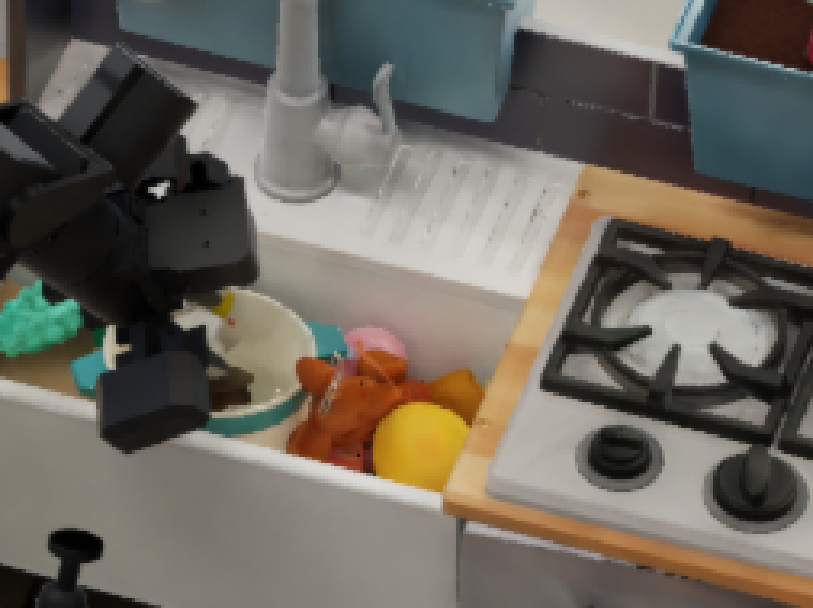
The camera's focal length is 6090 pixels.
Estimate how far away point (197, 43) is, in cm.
357.8
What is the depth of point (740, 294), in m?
3.489
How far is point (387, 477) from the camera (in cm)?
349.0
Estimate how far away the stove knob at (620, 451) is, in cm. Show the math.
Real span ≈ 3.6 cm
Edges: (588, 451), (652, 451)
Span in the image = 652 - 588 = 64 px
Distance from the camera = focal length × real span / span in the image = 6090 × 3.6 / 64 = 342.6 cm
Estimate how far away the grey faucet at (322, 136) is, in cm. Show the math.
Real span ≈ 8.2 cm
Edges: (263, 136), (401, 136)
Span in the image = 401 - 263 = 138 px
Distance from the camera = focal length × real span / span in the image = 6090 × 8.2 / 138 = 361.9 cm
